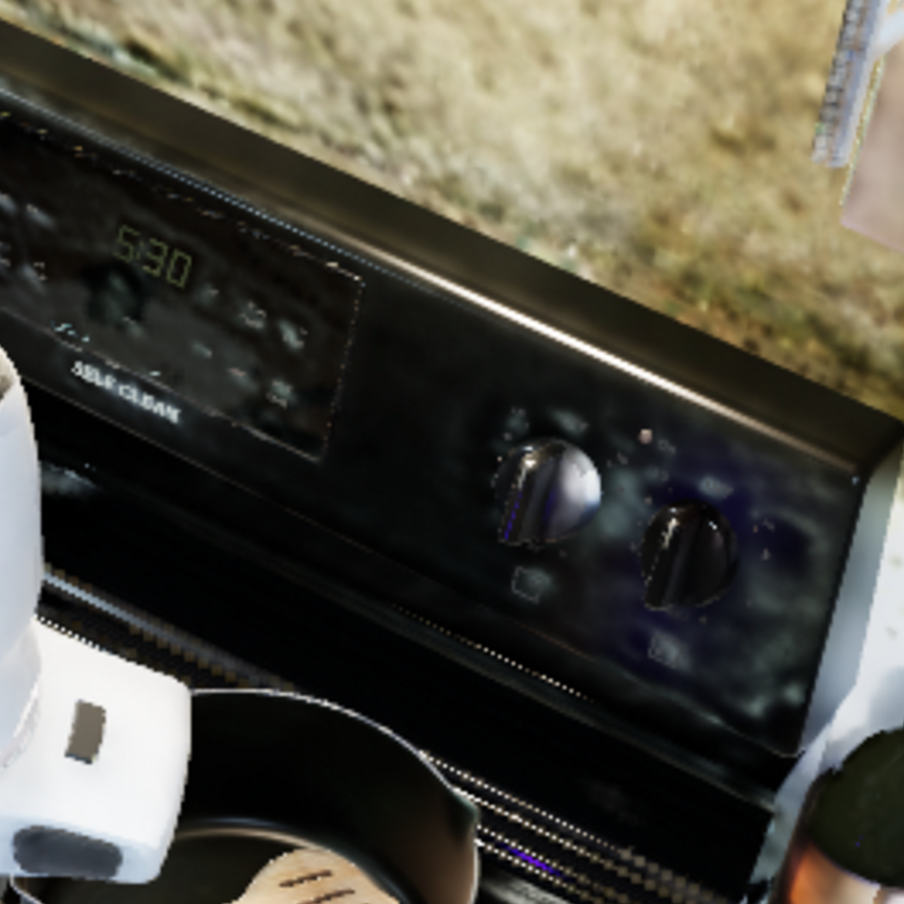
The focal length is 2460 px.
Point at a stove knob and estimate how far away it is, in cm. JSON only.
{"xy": [683, 533], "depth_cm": 108.5}
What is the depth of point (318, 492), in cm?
120.4
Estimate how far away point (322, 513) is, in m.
1.21
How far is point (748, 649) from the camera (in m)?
1.12
